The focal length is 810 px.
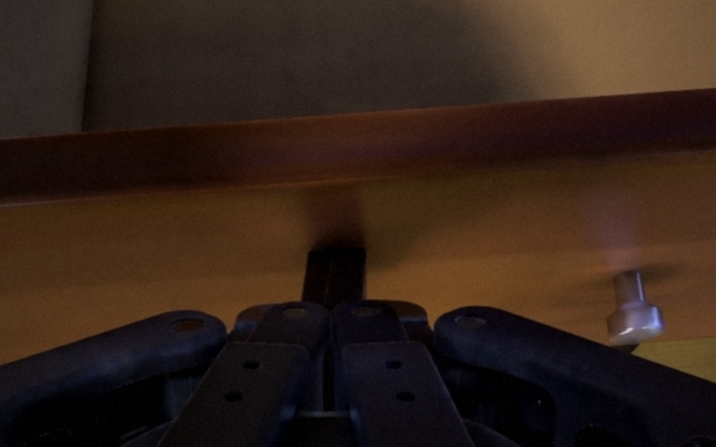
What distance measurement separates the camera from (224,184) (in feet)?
0.493

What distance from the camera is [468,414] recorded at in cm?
12.8

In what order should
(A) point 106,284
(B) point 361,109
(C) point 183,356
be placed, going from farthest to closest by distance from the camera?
1. (B) point 361,109
2. (A) point 106,284
3. (C) point 183,356

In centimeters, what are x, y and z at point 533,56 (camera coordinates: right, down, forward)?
(6.2, -5.9, 28.6)

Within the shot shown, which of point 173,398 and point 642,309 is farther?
point 642,309

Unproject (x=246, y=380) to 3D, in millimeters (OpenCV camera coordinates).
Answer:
(-14, 20, 102)

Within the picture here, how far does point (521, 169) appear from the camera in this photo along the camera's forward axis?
152 mm

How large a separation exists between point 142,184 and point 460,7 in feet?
0.592

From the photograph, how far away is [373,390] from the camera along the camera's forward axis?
99mm

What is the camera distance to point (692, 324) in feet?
0.808

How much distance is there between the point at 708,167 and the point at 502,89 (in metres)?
0.129

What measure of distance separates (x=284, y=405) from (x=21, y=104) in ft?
0.527

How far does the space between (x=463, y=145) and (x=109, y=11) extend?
7.58 inches

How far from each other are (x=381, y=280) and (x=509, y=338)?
0.075 meters

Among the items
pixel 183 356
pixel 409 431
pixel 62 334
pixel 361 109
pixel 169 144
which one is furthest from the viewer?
pixel 361 109

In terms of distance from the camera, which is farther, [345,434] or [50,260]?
[50,260]

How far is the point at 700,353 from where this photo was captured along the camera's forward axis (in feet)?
4.114

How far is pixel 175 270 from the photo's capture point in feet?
0.594

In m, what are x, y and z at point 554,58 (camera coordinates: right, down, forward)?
(0.069, -0.058, 0.285)

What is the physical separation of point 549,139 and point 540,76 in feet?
0.447

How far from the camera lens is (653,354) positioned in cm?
125.4

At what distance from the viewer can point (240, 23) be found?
29.4 cm

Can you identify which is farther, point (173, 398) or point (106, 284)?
point (106, 284)
